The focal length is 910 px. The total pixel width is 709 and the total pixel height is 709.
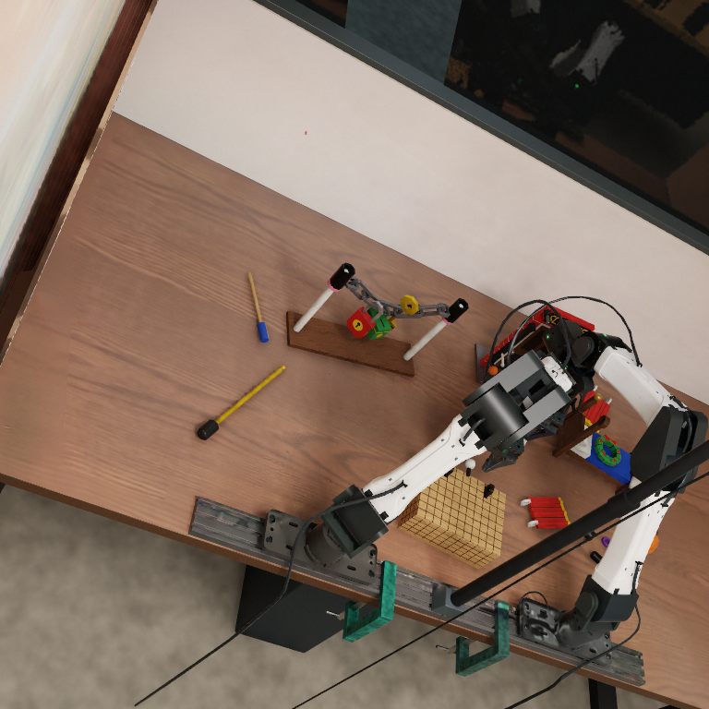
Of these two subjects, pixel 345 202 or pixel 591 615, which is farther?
pixel 345 202

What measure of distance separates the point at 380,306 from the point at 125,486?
56.1 centimetres

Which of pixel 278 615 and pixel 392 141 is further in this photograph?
pixel 278 615

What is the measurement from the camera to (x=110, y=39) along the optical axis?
3.726 feet

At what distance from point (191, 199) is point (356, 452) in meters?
0.584

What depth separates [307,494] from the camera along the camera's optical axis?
5.056 feet

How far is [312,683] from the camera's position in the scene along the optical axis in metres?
2.184

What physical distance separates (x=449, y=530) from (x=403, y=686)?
2.986 feet

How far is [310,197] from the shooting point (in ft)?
6.252

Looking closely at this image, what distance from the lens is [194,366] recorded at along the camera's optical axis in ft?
5.116

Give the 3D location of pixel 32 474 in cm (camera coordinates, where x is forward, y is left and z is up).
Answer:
(131.2, 46.1, -17.1)

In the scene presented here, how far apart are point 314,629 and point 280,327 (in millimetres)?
780

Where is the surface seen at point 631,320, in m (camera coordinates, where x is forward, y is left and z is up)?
(2.110, -0.640, 0.078)

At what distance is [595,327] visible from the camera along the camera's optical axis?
7.014ft

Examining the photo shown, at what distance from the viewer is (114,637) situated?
1999 millimetres

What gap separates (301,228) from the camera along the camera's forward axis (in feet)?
6.178

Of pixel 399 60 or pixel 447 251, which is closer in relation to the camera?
pixel 399 60

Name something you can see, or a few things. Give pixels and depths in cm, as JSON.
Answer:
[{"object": "red slatted panel", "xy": [551, 516], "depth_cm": 180.1}, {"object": "padlock", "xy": [363, 324], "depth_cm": 168.7}, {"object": "rack", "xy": [302, 329], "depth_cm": 172.0}, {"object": "wreath", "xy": [601, 454], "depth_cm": 190.9}]
